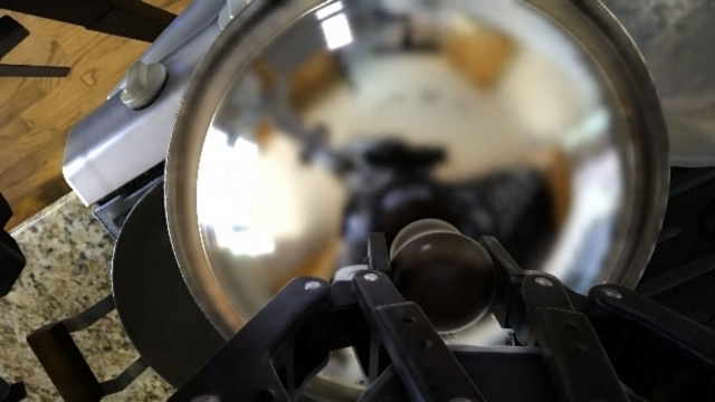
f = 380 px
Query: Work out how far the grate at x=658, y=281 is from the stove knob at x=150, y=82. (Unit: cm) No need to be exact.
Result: Around 56 cm.
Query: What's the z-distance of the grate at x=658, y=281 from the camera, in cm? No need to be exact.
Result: Around 41 cm.
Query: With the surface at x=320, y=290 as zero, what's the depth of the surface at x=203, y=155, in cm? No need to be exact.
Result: Around 8 cm.
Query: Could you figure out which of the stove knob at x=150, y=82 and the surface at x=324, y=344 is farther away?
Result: The stove knob at x=150, y=82.
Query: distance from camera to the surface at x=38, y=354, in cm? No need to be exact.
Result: Around 31 cm.
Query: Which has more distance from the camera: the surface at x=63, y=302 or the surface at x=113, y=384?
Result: The surface at x=63, y=302.
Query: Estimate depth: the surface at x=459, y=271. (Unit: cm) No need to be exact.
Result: Around 13 cm.
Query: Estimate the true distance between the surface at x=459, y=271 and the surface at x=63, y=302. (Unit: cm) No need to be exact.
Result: Around 51 cm.
